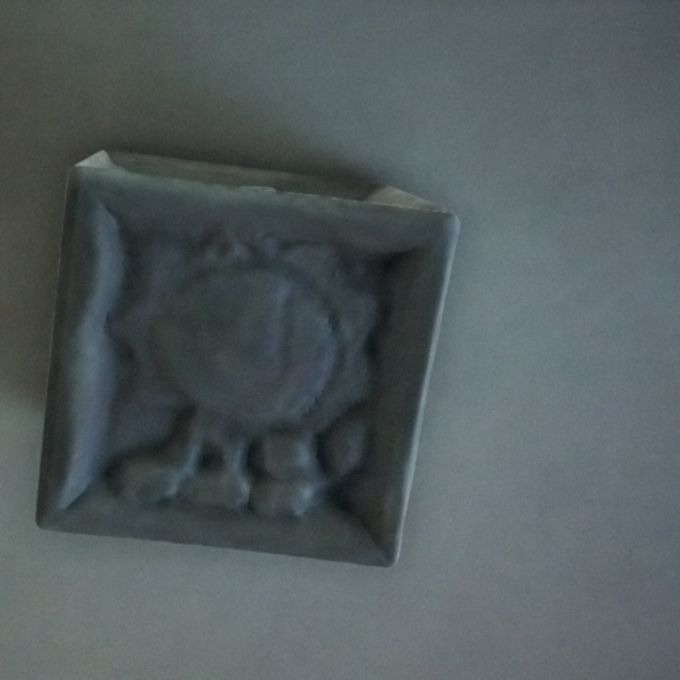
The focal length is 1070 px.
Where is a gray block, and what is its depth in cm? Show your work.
Location: (227, 365)
Edges: (51, 337), (430, 379)
Size in pixels = sqrt((430 - 51)^2 + (379 - 337)^2) = 381 px
Physical size: about 5.4 cm
Depth = focal length * physical size / size in pixels = 1070 * 5.4 / 381 = 15.2 cm
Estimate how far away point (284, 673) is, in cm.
22.3
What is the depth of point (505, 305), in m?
0.206
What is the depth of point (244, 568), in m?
0.218
